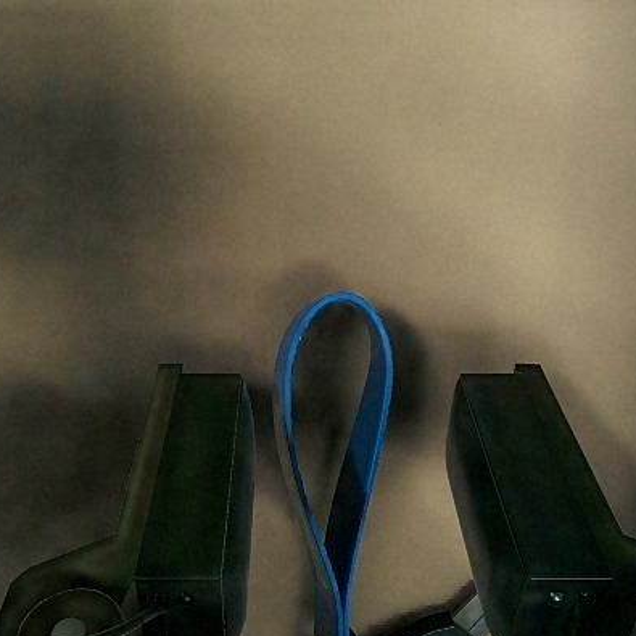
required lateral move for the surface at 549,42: right
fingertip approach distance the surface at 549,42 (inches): 1.0
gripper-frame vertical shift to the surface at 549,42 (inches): up: 2.4
